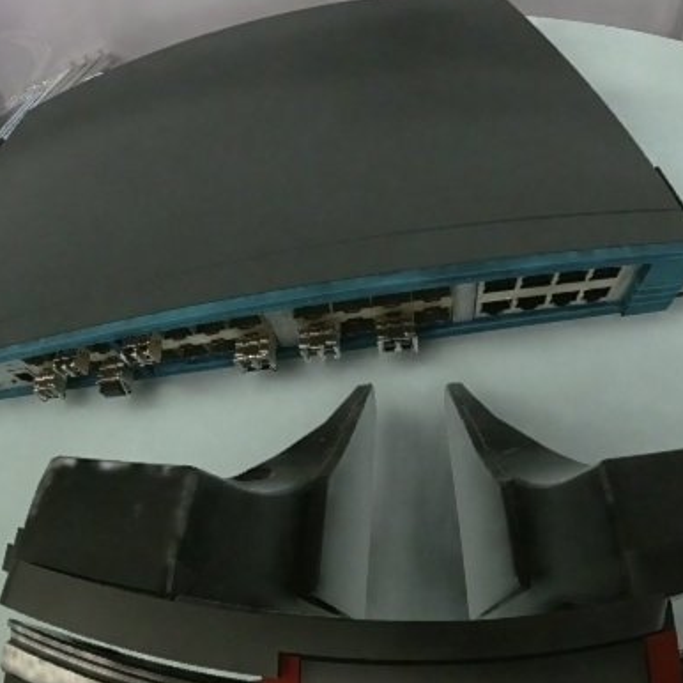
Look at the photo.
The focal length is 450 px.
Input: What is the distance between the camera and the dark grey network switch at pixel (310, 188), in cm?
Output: 17.1 centimeters.
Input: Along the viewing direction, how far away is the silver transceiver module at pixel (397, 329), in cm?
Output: 15.8 centimeters.
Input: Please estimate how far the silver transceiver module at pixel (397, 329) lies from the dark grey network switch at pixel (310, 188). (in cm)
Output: 6.6 centimeters.
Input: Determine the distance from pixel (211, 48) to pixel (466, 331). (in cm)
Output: 28.2 centimeters.
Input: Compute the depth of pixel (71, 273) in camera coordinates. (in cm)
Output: 17.8 centimeters.
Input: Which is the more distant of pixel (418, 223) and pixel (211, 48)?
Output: Pixel (211, 48).
